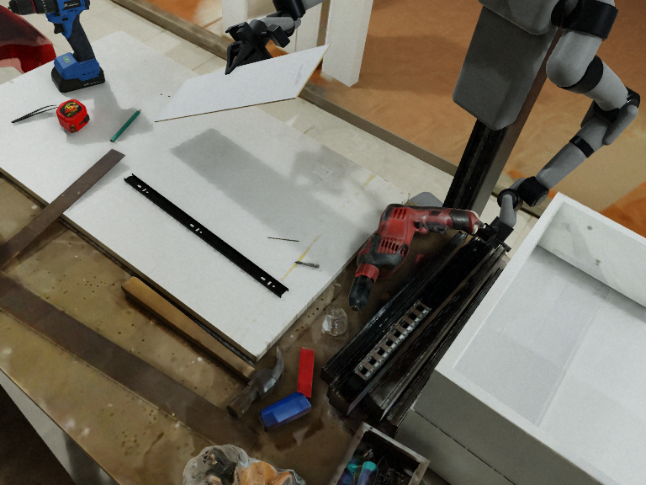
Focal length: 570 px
<question>Tell me the distance from the viewpoint to the hammer at (256, 385). Give it in mm. Number only.</question>
<answer>942</answer>
<question>The red corded drill at (378, 262) — depth? Give it in mm. Number only.</question>
<answer>1104</answer>
<question>Give me the range from the camera to the point at (576, 146). Give it in mm. Number only.</question>
<answer>1427</answer>
<question>Guess how far the thin rectangular board at (201, 89) is from the lens. Give it in mm. Number only.</question>
<answer>1239</answer>
<question>Roughly how far is the red corded drill at (378, 262) from the thin rectangular board at (201, 89) in the actual scene? Give it in mm. Number only.</question>
<answer>543</answer>
<question>Tell me which of the point at (447, 327) and the point at (478, 50) sits nearer to the lens.</question>
<answer>point at (447, 327)</answer>
<question>Which is the more faraway one, the point at (304, 279) or the point at (498, 27)?</question>
<answer>point at (498, 27)</answer>
<question>Can you measure the point at (576, 146) to the point at (464, 320)? Give it in mm. Number only.</question>
<answer>643</answer>
